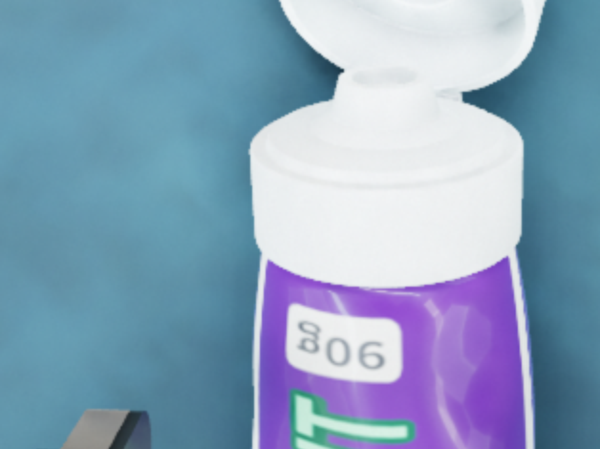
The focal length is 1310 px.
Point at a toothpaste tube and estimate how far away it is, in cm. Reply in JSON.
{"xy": [388, 264], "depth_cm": 14.4}
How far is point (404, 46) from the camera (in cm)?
17.4
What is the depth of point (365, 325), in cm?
14.8
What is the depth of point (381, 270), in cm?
14.4
